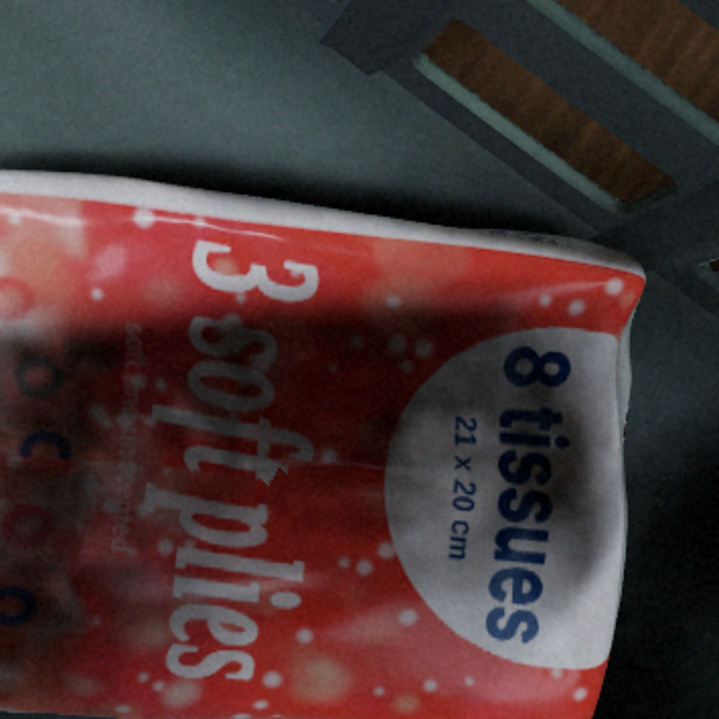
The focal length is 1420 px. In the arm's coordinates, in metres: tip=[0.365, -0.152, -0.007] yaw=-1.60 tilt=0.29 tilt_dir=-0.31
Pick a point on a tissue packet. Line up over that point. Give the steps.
Tissue packet: pixel (288, 444)
Where the gripper would land: (193, 615)
Offset right in the image ~ 0.008 m
Offset up in the image ~ 0.017 m
Image right, in the arm's axes = (cos(yaw), sin(yaw)) = (cos(-1.60), sin(-1.60)) = (-0.029, -1.000)
Image up, in the arm's axes = (-sin(yaw), cos(yaw)) = (1.000, -0.029)
Move = offset right * image right + offset up * image up = 0.008 * (-0.029, -1.000) + 0.017 * (1.000, -0.029) = (0.017, -0.008) m
Goal = tip + move = (0.365, -0.152) + (0.017, -0.008) = (0.382, -0.160) m
Distance to move = sqrt(0.017**2 + (-0.008)**2) = 0.019 m
Lined up to begin with (within 0.02 m)? 0.019 < 0.02, so yes
